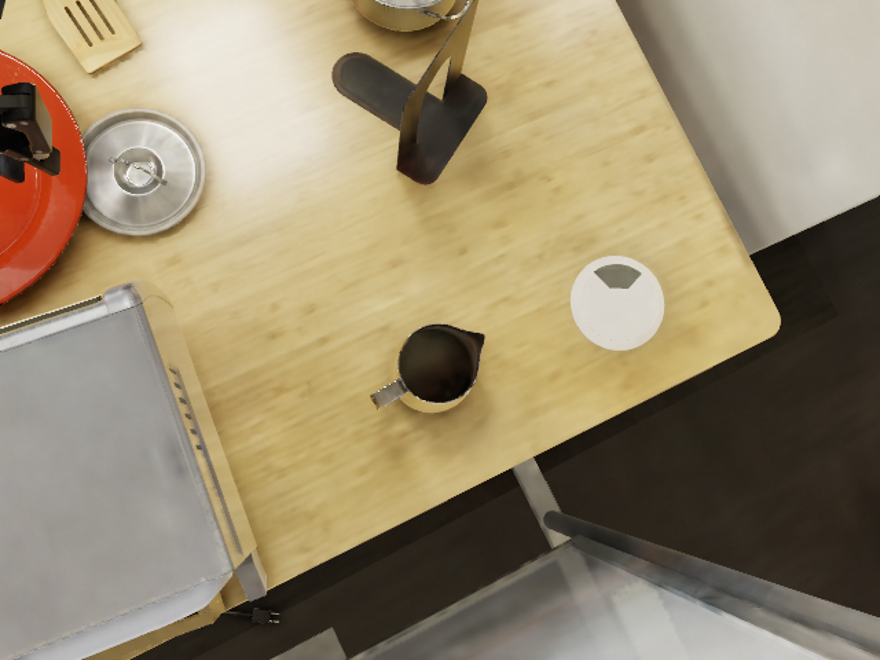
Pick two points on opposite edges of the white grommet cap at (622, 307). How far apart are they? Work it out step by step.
Physical span: about 7.3 cm
Edges: (580, 306), (655, 308)
Span in pixels = sqrt((655 - 580)^2 + (308 - 306)^2) = 75 px
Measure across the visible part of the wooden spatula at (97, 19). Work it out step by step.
Physical span: about 5.9 cm
Edges: (64, 41), (118, 6)
Span in pixels = sqrt((118 - 64)^2 + (41 - 6)^2) = 64 px
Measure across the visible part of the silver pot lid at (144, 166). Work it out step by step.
Physical span: about 12.1 cm
Edges: (144, 107), (144, 235)
Span in pixels = 235 - 107 = 128 px
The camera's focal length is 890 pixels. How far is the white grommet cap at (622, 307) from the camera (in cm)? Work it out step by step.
Depth = focal length * physical span / span in pixels = 890 * 7.3 / 75 = 86.6 cm
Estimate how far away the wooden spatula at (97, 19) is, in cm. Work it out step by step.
Depth = focal length * physical span / span in pixels = 890 * 5.9 / 64 = 82.0 cm
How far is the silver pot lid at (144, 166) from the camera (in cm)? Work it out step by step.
Depth = focal length * physical span / span in pixels = 890 * 12.1 / 128 = 84.1 cm
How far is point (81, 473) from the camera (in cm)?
54.0
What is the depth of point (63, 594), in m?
0.53
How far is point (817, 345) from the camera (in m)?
1.77
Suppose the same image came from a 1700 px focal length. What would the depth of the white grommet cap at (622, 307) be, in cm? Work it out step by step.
Depth = focal length * physical span / span in pixels = 1700 * 7.3 / 75 = 165.5 cm
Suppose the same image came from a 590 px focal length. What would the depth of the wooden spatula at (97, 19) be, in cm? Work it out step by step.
Depth = focal length * physical span / span in pixels = 590 * 5.9 / 64 = 54.4 cm
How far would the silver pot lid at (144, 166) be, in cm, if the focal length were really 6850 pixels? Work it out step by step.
Depth = focal length * physical span / span in pixels = 6850 * 12.1 / 128 = 647.5 cm
